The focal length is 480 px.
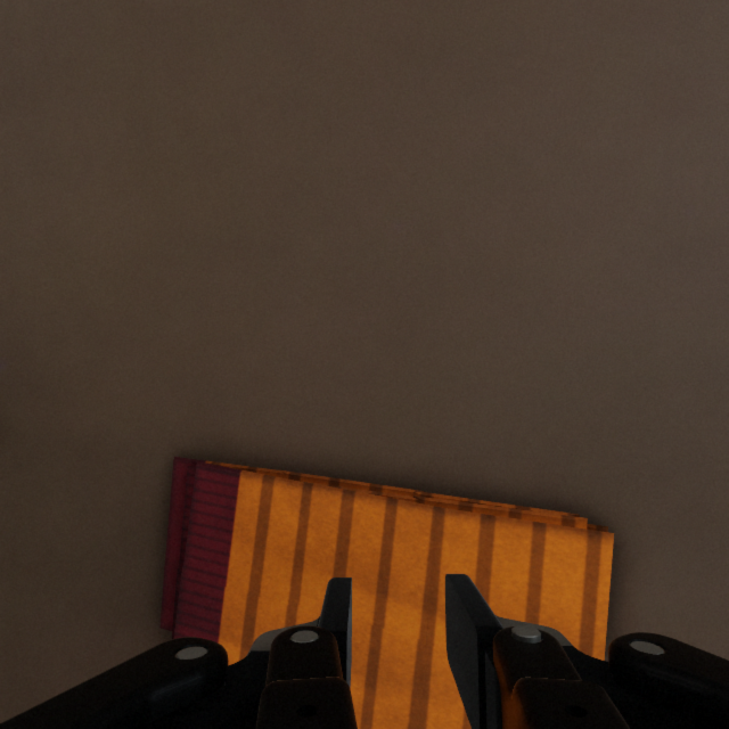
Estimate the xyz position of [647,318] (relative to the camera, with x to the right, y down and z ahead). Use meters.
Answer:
(0.150, -0.024, 0.255)

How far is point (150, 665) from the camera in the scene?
76 mm

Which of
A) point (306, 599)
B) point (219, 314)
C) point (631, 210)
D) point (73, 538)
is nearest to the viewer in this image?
point (631, 210)

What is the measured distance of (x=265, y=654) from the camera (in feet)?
0.299

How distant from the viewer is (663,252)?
0.255 m

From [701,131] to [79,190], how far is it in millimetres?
405

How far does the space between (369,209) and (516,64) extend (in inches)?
4.58

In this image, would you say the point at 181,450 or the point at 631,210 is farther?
the point at 181,450

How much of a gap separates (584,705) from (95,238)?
397 mm

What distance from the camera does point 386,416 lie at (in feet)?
0.956

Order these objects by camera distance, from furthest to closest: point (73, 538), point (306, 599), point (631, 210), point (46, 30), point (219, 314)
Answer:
1. point (46, 30)
2. point (73, 538)
3. point (219, 314)
4. point (306, 599)
5. point (631, 210)

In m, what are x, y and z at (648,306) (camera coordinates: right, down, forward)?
(0.150, -0.030, 0.255)

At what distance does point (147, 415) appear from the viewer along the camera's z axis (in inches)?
13.29

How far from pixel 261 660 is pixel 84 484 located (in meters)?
0.321

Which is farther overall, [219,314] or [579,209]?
[219,314]

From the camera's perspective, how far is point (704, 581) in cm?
24.4

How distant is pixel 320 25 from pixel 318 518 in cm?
31.2

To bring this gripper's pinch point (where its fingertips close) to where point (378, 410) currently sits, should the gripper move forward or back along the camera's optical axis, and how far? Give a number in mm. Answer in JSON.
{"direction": "forward", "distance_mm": 164}

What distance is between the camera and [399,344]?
0.291 m

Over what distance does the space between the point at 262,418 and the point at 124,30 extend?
30.6 centimetres

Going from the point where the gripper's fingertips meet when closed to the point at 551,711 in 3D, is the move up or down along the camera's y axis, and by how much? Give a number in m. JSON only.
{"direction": "up", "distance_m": 0.026}

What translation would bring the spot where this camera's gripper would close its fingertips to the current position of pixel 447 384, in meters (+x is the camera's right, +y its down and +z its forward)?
(0.039, -0.056, 0.153)

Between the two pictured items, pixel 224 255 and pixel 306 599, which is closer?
pixel 306 599

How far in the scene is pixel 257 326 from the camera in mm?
317

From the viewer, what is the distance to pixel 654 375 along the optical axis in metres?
0.253

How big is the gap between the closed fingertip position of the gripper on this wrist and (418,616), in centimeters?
15.2

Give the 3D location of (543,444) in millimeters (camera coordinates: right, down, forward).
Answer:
(99, 44, 267)
